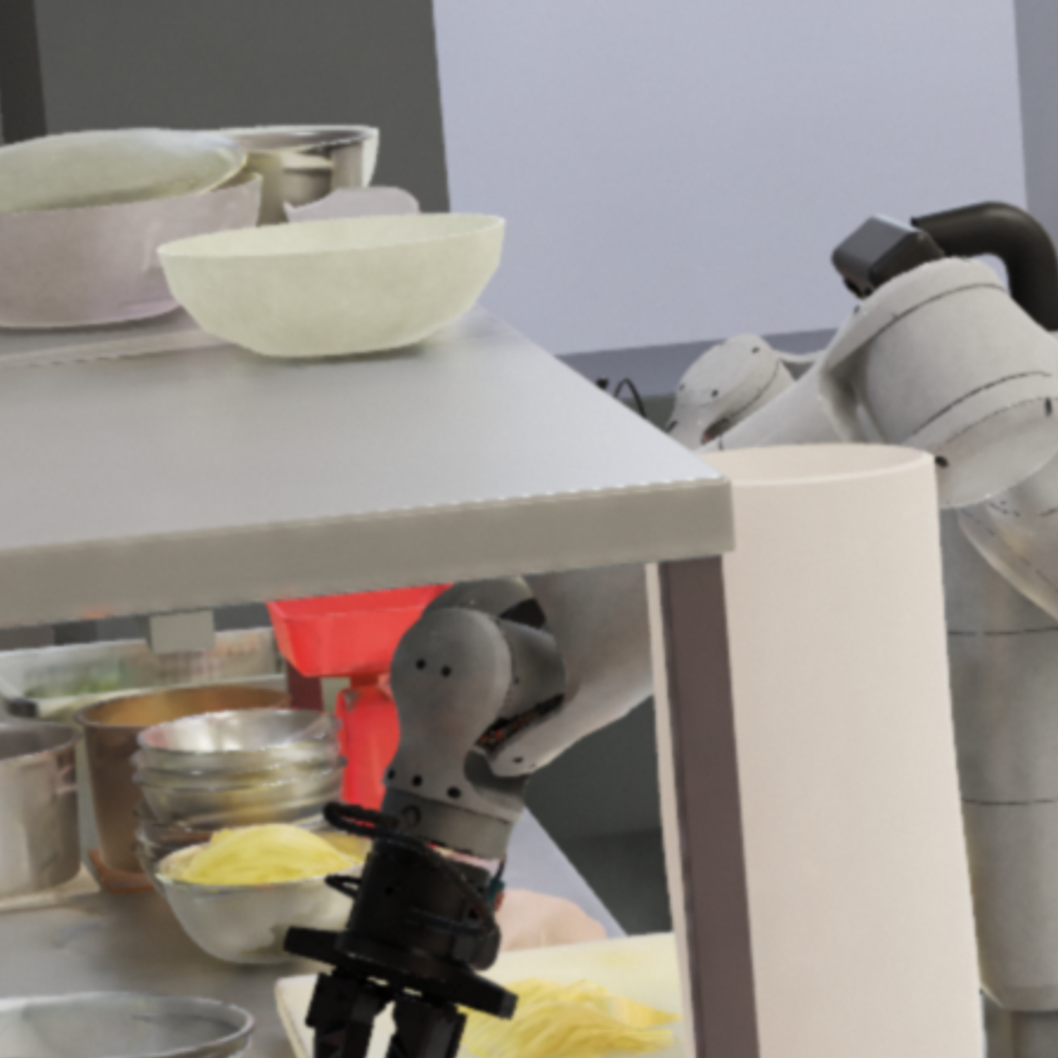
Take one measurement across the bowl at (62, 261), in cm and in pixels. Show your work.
Physical span ≈ 12.0 cm
Edges: (65, 135), (84, 324)
Span in pixels = √((84 − 65)² + (324 − 135)²) = 190 px
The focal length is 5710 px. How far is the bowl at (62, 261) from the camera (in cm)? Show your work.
Depth = focal length × physical span / span in pixels = 5710 × 12.0 / 190 = 360.6 cm
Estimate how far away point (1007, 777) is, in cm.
356.5
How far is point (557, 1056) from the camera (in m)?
3.78
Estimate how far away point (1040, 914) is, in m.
3.59
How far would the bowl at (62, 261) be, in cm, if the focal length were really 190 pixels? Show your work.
Depth = focal length × physical span / span in pixels = 190 × 12.0 / 190 = 12.0 cm
